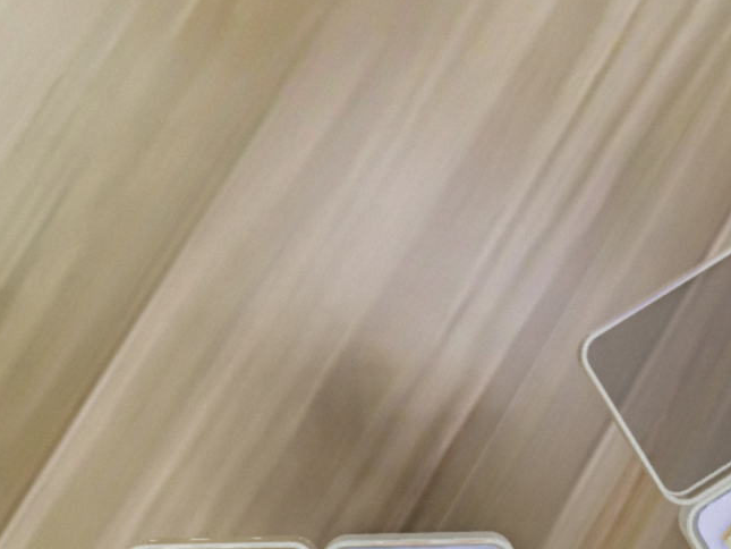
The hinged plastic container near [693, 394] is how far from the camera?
Somewhere near 18.9 centimetres.
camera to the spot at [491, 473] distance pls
That's 19.3 centimetres.
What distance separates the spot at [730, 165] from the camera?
Looks like 19.6 centimetres.
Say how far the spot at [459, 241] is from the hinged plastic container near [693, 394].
My estimate is 8.5 centimetres.
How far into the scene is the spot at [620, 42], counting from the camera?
Around 20.2 centimetres.
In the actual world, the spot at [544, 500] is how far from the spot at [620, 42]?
Estimated: 14.5 centimetres.
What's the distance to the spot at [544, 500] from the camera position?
Maybe 19.1 centimetres.
